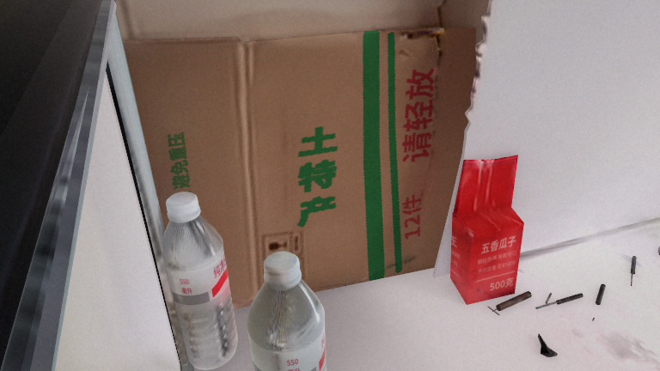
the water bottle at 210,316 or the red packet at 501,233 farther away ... The red packet
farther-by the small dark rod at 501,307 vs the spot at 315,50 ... 11.9 cm
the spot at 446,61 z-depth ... 60.9 cm
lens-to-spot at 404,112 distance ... 62.3 cm
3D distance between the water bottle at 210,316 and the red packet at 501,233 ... 37.0 cm
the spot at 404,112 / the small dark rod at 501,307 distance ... 29.4 cm
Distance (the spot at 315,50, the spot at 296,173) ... 15.1 cm
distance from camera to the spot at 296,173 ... 61.1 cm
